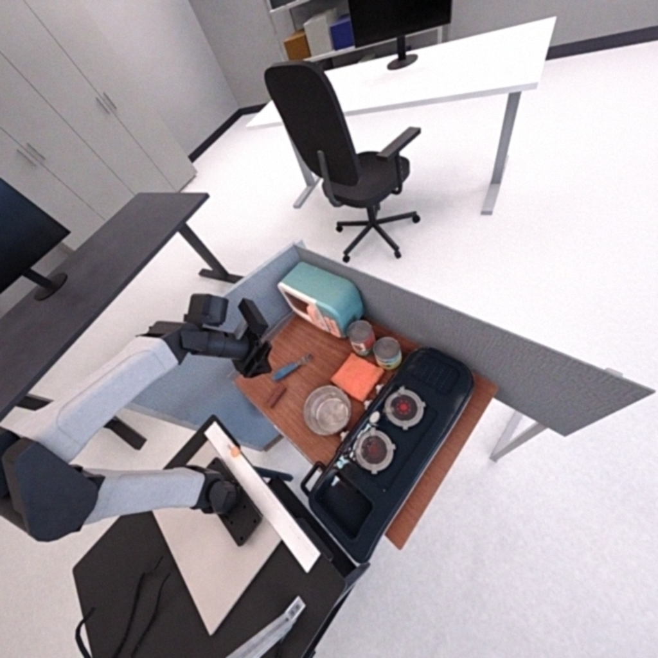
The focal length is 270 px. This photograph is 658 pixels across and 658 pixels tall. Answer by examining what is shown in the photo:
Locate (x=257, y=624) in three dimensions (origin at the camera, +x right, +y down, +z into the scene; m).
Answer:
(-0.138, 0.567, 0.521)

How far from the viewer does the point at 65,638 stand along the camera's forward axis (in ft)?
4.065

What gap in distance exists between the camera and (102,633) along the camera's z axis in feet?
1.926

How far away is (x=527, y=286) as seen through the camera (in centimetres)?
148.6

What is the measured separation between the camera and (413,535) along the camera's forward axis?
1.075 metres

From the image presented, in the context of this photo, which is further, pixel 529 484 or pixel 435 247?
pixel 435 247

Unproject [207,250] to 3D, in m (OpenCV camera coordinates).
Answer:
(-0.922, -0.591, 2.055)

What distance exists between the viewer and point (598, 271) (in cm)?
141.8

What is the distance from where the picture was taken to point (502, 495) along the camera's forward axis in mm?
1061

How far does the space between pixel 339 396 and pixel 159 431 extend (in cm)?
153.8

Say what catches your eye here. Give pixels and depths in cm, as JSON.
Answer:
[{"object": "tomato sauce can", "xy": [358, 334], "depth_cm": 70.3}, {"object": "orange cloth", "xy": [360, 372], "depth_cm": 71.6}, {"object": "silver metal pot", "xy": [324, 414], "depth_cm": 69.4}, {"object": "black toy stove", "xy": [381, 453], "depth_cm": 56.6}]

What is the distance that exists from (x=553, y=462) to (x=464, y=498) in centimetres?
37.3

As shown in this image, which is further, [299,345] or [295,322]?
[295,322]

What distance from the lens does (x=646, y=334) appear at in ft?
3.955

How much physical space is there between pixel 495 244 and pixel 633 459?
4.033 feet

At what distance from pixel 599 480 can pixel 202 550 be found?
1.347m

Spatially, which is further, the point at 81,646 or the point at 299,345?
the point at 299,345

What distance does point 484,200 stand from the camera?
1876 millimetres
